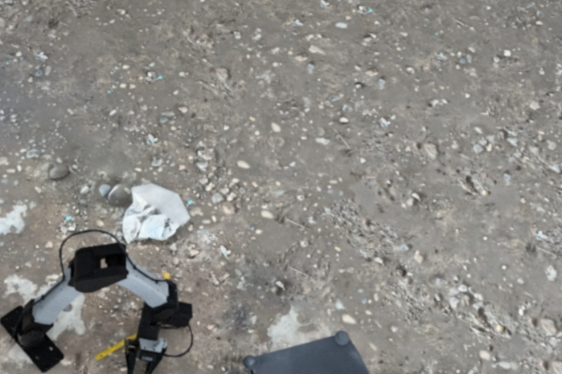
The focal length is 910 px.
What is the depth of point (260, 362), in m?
2.235
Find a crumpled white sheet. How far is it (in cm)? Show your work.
Location: (151, 200)
Opposite edges: (124, 215), (185, 208)
Apparent span = √((185 - 124)² + (215 - 208)²) = 61 px
Actual span ≈ 17.9 cm
Depth = focal length × actual span / apparent span = 910 × 17.9 / 61 = 267.0 cm
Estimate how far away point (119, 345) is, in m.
2.389
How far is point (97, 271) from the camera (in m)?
2.119
